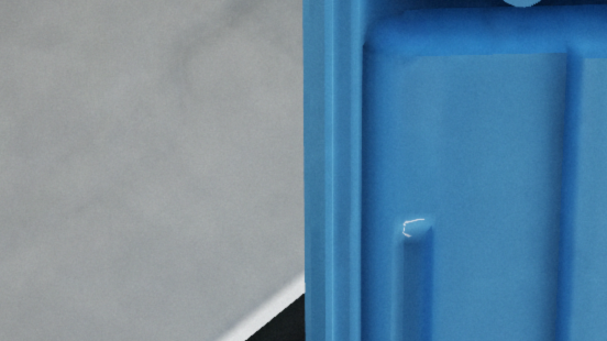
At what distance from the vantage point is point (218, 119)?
307mm

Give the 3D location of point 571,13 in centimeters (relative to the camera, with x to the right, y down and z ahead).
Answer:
(2.0, -1.2, 9.0)

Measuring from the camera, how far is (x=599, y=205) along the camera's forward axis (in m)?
0.087

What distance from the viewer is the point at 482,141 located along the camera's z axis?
0.289ft

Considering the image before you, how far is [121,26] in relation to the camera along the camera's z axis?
0.313 meters

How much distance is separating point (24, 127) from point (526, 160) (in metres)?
0.215

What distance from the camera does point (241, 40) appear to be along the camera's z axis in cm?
32.4

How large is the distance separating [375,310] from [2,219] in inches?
7.65

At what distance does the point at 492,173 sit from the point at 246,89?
9.02 inches

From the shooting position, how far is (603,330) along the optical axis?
3.55 inches

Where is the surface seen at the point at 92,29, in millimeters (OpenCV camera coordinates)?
(-52, -35, 310)

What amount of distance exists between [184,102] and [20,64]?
0.040 m

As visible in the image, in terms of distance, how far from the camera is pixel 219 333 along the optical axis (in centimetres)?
27.3

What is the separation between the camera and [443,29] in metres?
0.089

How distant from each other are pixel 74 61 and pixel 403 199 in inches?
8.81

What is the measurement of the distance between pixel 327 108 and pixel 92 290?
0.669 feet

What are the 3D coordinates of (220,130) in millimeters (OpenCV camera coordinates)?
(-20, -10, 306)

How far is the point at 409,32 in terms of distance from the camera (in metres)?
0.088
